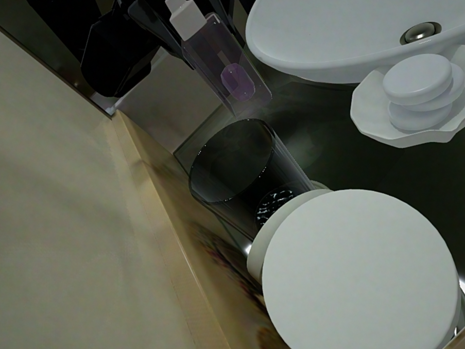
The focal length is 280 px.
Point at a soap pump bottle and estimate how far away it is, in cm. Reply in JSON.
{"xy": [228, 77], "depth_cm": 25.6}
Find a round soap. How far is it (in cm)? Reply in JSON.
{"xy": [426, 70], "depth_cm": 20.6}
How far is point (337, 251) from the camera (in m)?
0.131
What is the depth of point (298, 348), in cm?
11.8
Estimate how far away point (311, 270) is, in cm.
13.3
